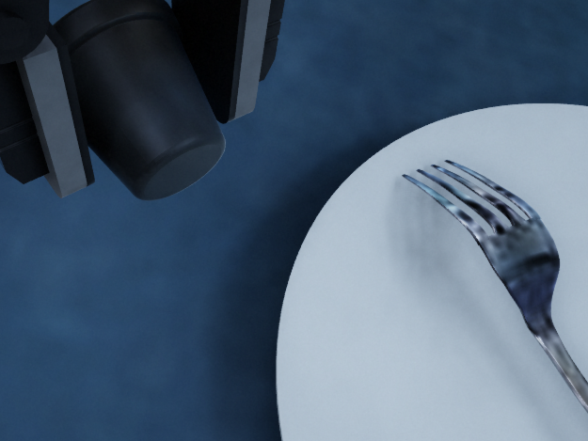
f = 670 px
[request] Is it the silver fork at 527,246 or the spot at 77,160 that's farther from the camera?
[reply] silver fork at 527,246
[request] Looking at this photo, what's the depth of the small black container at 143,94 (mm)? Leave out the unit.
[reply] 120
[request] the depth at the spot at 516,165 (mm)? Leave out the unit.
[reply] 224
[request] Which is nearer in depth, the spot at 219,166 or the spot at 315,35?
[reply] spot at 219,166
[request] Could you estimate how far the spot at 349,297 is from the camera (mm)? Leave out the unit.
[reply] 185
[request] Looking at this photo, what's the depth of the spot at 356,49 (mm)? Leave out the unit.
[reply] 257
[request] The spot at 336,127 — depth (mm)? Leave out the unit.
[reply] 234
